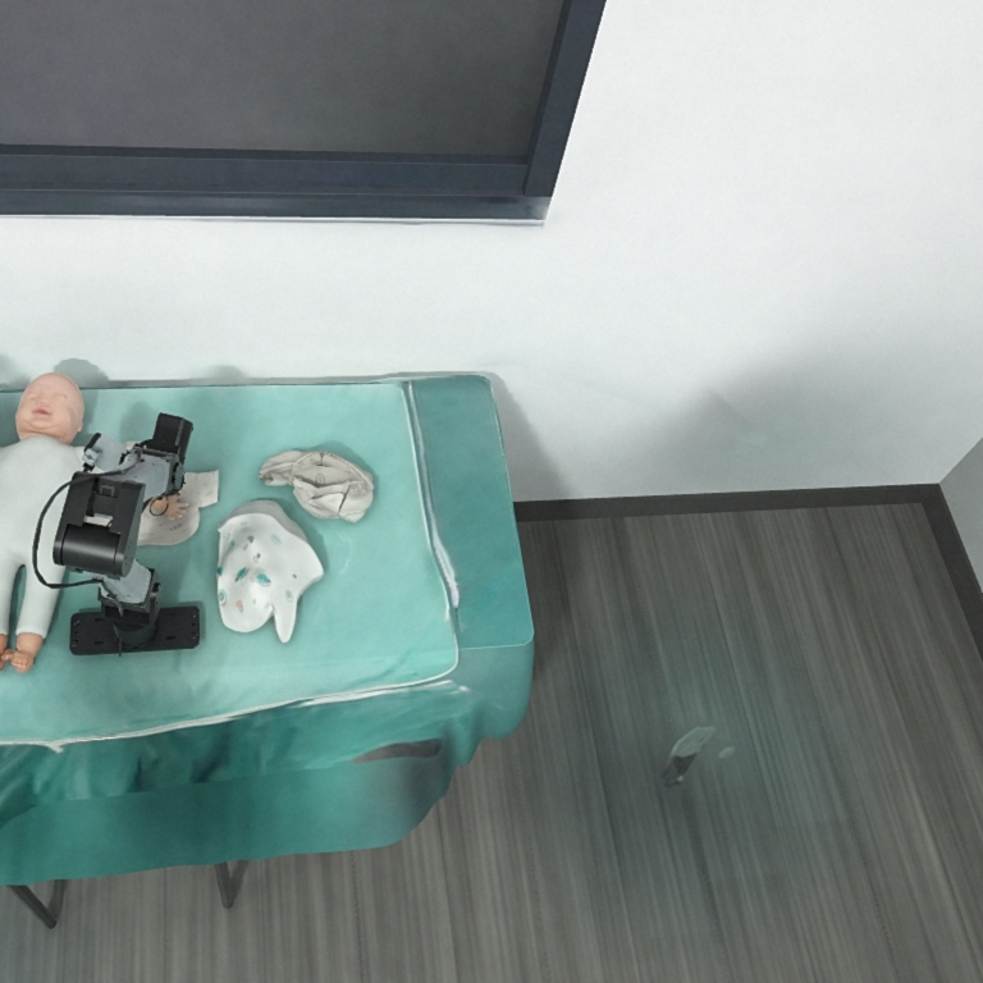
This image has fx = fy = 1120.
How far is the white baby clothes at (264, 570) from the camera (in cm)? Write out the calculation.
Actual size ≈ 17.8 cm
Edge pixels: (216, 569), (323, 572)
Size in pixels = √((323 − 216)² + (572 − 569)²) = 107 px
Depth = focal length × actual size ÷ size in pixels = 1120 × 17.8 ÷ 107 = 186.3 cm
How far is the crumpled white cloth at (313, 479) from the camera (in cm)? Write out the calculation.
Actual size ≈ 20.7 cm
Edge pixels: (270, 457), (368, 507)
Size in pixels = √((368 − 270)² + (507 − 457)²) = 110 px
Depth = focal length × actual size ÷ size in pixels = 1120 × 20.7 ÷ 110 = 210.8 cm
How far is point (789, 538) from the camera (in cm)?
295.0
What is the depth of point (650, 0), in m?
1.581
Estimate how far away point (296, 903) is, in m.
2.292
